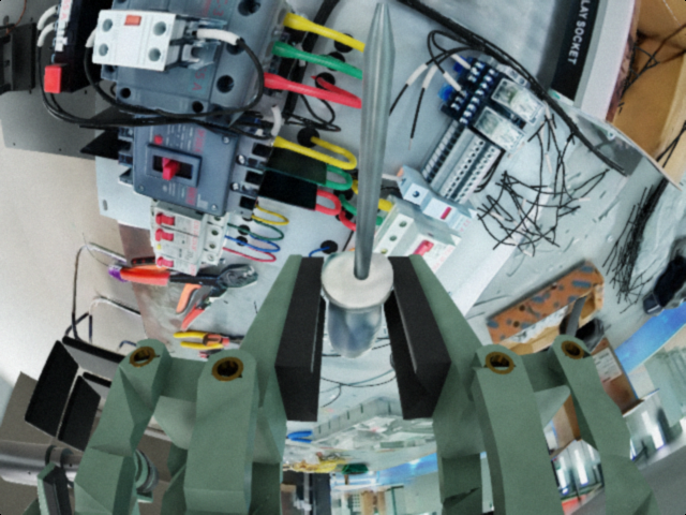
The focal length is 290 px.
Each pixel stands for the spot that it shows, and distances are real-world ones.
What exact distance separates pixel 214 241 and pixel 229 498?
0.271 m

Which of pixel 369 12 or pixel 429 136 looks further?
pixel 429 136

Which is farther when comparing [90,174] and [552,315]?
[90,174]

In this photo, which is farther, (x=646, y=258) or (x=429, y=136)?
(x=646, y=258)

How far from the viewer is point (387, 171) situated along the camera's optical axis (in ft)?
0.912

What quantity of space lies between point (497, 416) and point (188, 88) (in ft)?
0.562

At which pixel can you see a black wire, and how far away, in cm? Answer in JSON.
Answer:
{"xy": [105, 98], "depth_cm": 10.4}

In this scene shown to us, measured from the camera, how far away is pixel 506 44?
0.195 meters

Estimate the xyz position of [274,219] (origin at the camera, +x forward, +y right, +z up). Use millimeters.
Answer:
(310, -73, 41)

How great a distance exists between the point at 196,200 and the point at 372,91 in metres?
0.217

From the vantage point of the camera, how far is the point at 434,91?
22.4 centimetres

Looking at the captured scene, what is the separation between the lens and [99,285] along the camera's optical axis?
1319 mm

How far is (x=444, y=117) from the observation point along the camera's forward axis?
9.48 inches

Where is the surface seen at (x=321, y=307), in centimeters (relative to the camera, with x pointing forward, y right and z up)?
(10.1, -0.8, -1.7)

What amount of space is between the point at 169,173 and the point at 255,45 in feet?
0.382

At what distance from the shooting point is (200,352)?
0.530 metres

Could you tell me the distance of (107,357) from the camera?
36.20 inches

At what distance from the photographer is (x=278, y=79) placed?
0.148 m

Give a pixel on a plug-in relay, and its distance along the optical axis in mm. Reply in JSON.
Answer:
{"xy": [522, 106], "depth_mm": 166}
